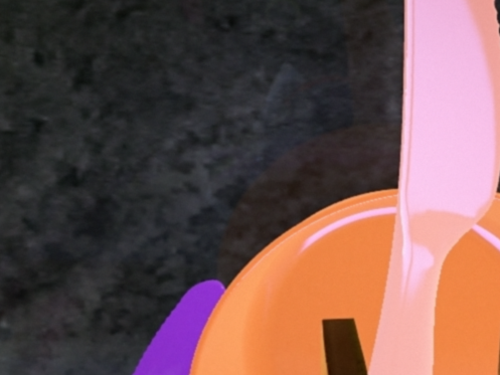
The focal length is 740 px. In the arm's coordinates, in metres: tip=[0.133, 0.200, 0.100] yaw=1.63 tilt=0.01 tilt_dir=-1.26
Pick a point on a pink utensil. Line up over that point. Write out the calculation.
Pink utensil: pixel (452, 191)
Going straight down, the gripper lands at: (409, 320)
Offset right in the image ≈ 0.005 m
Offset up in the image ≈ 0.037 m
Image right, in the arm's axes = (cos(yaw), sin(yaw)) = (cos(1.63), sin(1.63)) = (-0.059, 0.998)
Image up, in the arm's axes = (-sin(yaw), cos(yaw)) = (-0.998, -0.059)
Move = offset right × image right + offset up × image up = 0.005 × (-0.059, 0.998) + 0.037 × (-0.998, -0.059) = (-0.037, 0.003) m
New position = tip + move = (0.133, 0.200) + (-0.037, 0.003) = (0.096, 0.203) m
Length of the move = √((-0.037)² + 0.003²) = 0.037 m
Lined up before moving (within 0.02 m)? 0.037 ≥ 0.02, so no
